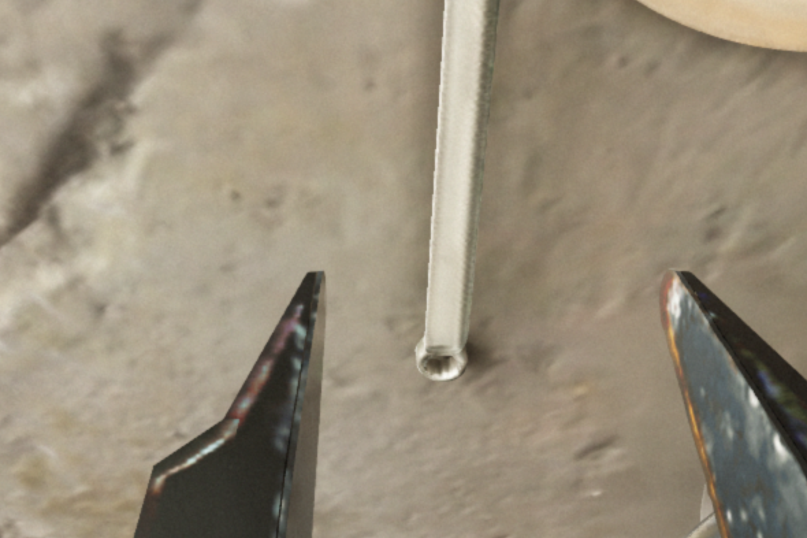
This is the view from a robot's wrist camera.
Q1. depth from camera for the tan gasket ring at pixel 789,18
A1. ~13.2 cm

Q2. How far should I advance the hand so its fingertips are level with the long silver ring spanner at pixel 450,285?
A2. ~4.2 cm

Q3. For alignment with the long silver ring spanner, what lateral step should the arm take?
A3. left by 0.1 cm

Q4. How far is point 752,203 from the end effector fingertips?
A4. ~8.7 cm

